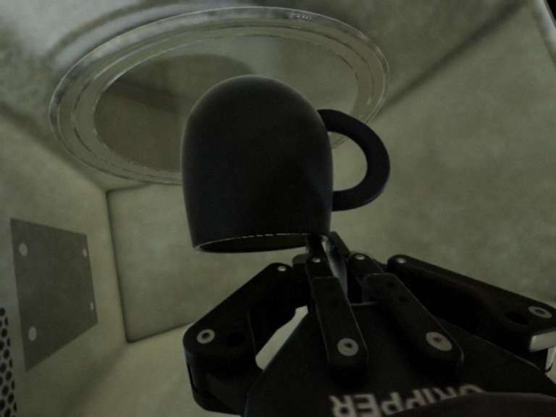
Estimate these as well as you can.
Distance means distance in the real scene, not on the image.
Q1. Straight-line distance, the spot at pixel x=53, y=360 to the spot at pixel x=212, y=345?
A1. about 174mm

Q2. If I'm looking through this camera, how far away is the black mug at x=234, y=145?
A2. about 124mm

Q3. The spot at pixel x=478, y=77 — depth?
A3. about 204mm

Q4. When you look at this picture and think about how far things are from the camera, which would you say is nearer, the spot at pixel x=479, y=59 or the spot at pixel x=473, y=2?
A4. the spot at pixel x=473, y=2

